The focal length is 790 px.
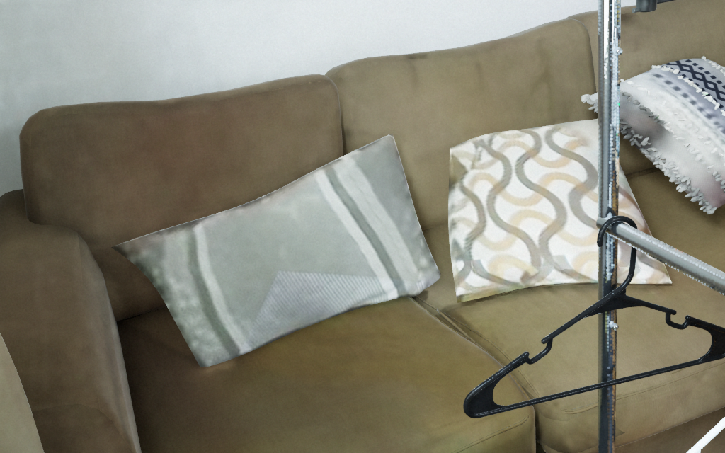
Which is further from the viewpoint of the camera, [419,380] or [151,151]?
[151,151]

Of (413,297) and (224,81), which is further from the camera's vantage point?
(224,81)

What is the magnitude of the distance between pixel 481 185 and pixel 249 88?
564 mm

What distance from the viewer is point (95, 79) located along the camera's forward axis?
6.338 feet

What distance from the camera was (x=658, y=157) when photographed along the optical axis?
1768 mm

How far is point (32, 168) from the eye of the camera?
158.4 cm

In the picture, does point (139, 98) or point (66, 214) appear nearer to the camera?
point (66, 214)

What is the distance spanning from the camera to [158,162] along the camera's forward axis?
64.35 inches

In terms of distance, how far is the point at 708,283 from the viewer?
79.7 cm

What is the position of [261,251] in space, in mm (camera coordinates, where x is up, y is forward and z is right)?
(-51, 1601, -205)

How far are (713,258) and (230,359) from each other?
3.393 feet

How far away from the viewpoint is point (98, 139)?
1.604m

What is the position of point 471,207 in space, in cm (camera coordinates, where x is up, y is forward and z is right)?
(4.1, 165.9, 23.1)

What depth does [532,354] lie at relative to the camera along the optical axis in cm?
138.9

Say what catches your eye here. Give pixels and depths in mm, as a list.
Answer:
- grey striped pillow [334, 221]: 1671 mm
- black hanger [476, 404]: 965 mm
- chrome clothes rack [608, 190]: 920 mm

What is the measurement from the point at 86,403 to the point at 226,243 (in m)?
0.603

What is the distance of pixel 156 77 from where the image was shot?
199.1cm

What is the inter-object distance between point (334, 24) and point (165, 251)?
91.9 centimetres
